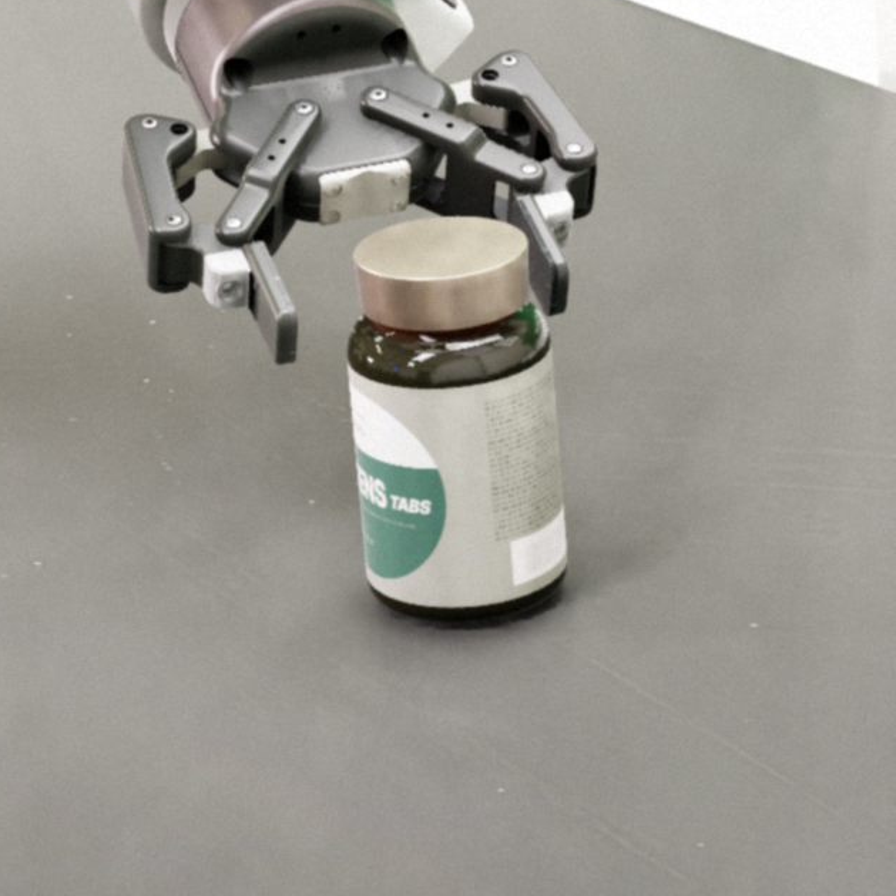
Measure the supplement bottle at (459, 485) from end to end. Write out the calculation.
Physical size ≈ 9.4 cm
Endpoints: (447, 330), (470, 622)
Apparent size = √((470 - 447)² + (622 - 330)²) = 293 px
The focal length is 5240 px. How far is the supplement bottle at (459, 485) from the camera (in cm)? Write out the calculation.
Depth = focal length × physical size / apparent size = 5240 × 9.4 / 293 = 168.1 cm
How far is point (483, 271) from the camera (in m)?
1.595
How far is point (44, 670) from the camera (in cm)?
163.4
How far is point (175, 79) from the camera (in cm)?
215.6
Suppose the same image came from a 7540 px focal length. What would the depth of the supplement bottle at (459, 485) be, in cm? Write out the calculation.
Depth = focal length × physical size / apparent size = 7540 × 9.4 / 293 = 241.9 cm
